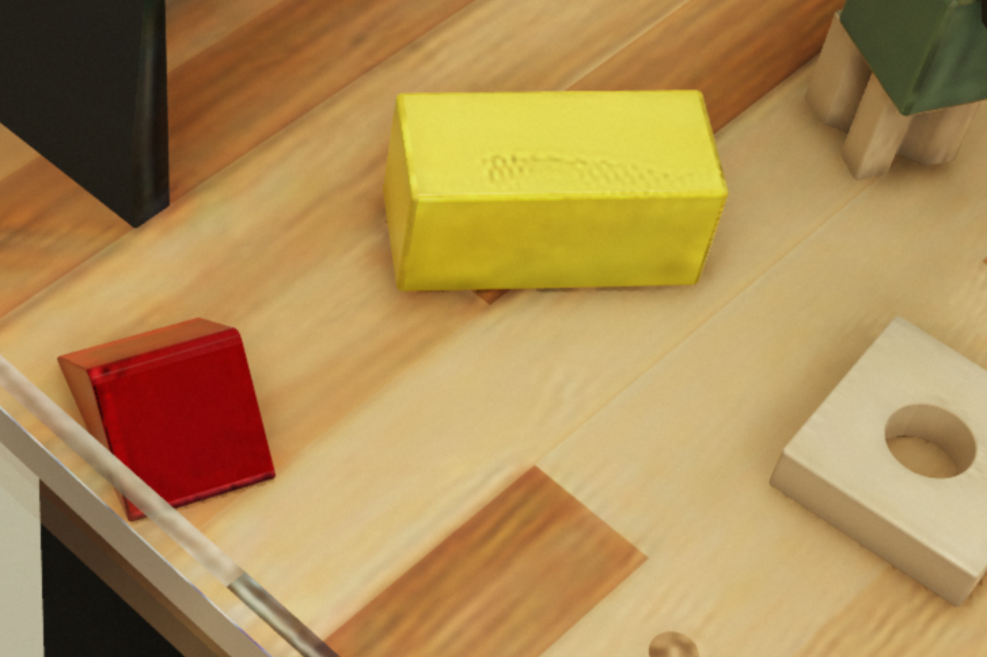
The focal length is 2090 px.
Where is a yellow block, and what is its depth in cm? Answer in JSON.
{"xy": [555, 163], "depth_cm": 39.6}
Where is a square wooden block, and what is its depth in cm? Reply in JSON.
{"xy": [896, 390], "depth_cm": 39.4}
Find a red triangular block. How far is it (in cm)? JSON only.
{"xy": [186, 437], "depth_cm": 37.6}
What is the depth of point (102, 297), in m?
0.40
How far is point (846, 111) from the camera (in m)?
0.44
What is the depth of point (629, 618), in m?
0.37
